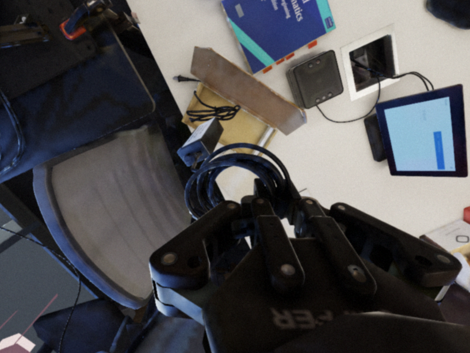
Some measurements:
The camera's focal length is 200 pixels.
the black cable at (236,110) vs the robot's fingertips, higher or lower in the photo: Higher
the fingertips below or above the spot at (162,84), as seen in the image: Below
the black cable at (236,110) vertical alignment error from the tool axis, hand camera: Up 3.3 cm
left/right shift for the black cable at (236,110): Left 2.7 cm
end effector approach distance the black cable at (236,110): 34.5 cm
